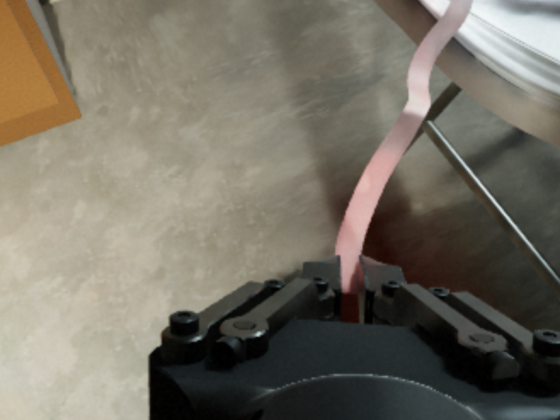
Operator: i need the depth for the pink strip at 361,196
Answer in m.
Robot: It's roughly 0.25 m from the lens.
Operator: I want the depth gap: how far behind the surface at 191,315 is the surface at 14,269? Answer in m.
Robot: by 1.11 m
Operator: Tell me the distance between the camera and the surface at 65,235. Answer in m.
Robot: Roughly 1.27 m.
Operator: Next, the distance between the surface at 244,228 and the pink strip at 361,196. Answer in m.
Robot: About 1.01 m apart.
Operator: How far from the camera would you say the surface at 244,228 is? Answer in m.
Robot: About 1.26 m from the camera.
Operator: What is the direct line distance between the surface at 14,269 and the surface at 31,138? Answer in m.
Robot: About 0.36 m.
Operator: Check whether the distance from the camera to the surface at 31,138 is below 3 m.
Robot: Yes.
